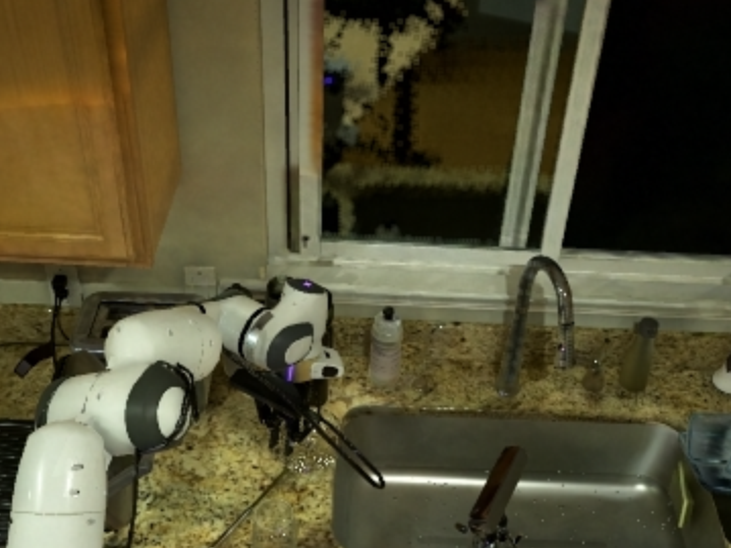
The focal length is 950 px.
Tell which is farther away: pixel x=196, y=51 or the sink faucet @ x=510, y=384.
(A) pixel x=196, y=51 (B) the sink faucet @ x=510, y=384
B
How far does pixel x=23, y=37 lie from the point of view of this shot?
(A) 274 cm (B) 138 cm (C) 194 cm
B
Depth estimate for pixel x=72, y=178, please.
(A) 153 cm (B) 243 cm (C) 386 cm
A
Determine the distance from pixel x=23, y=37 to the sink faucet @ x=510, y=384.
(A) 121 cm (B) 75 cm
A
